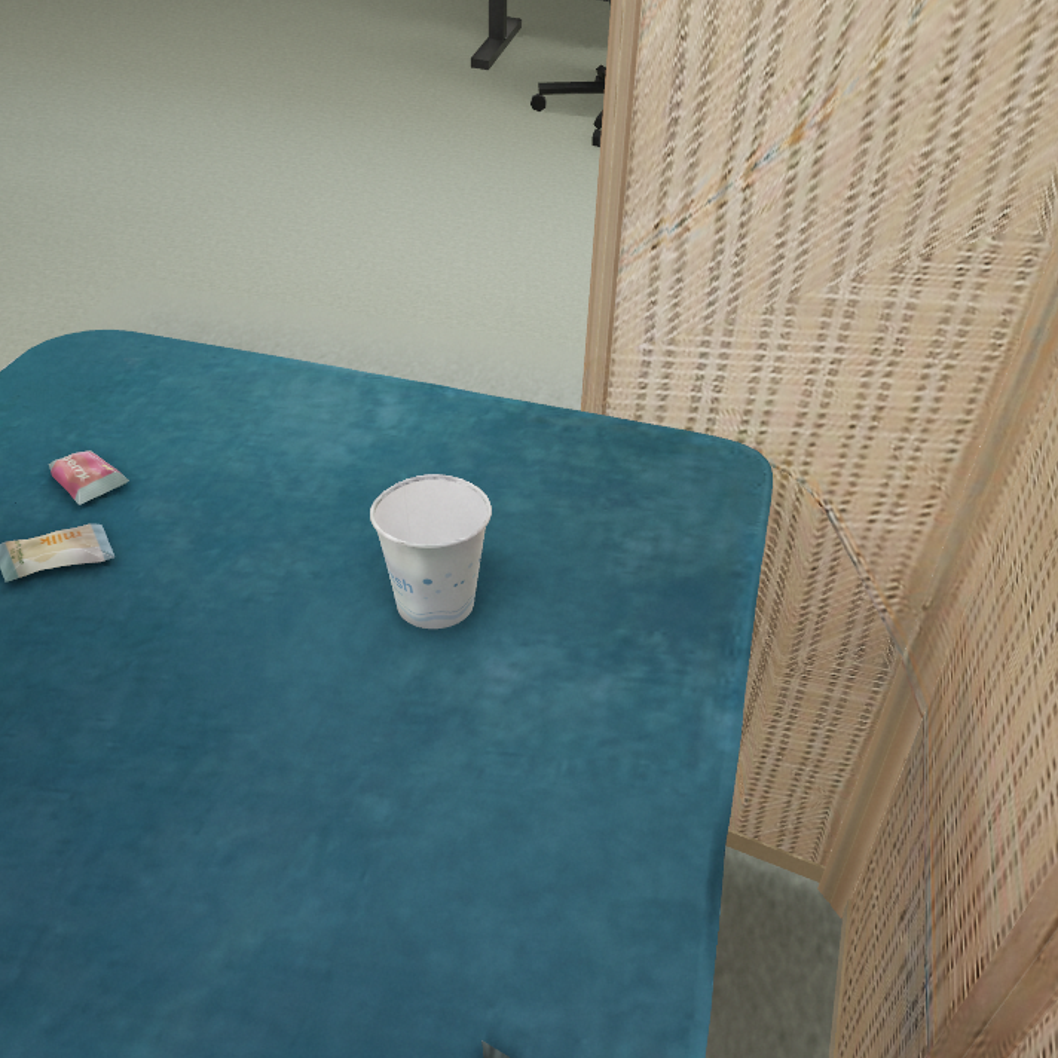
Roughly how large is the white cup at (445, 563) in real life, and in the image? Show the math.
Physical span ≈ 11.1 cm
Opposite edges: (419, 475), (462, 619)
Span in the image = √((462 - 419)² + (619 - 475)²) = 150 px
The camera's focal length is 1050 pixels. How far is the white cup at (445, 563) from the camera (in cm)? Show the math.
Distance from the camera = focal length · physical span / span in the image = 1050 · 11.1 / 150 = 77.7 cm
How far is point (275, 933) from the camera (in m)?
0.586
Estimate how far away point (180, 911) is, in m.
0.589
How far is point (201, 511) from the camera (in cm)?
84.6
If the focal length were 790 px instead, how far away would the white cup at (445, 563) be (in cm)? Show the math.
Distance from the camera = focal length · physical span / span in the image = 790 · 11.1 / 150 = 58.5 cm
